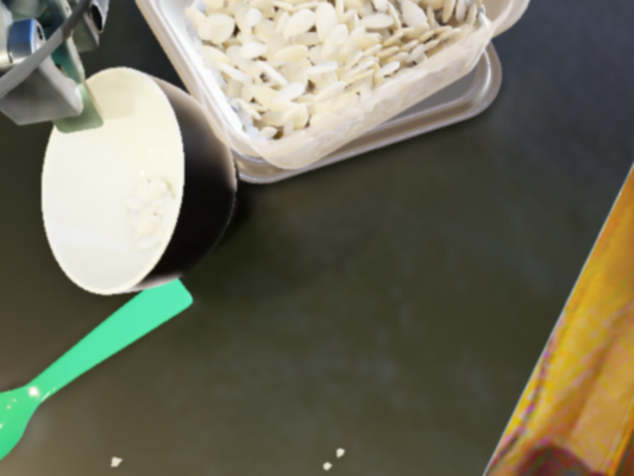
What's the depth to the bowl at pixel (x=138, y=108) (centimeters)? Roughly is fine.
~46 centimetres.
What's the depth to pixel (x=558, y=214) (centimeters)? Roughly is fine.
~47 centimetres.
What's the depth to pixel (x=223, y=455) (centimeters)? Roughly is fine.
~45 centimetres.
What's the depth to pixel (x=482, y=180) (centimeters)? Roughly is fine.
~48 centimetres.
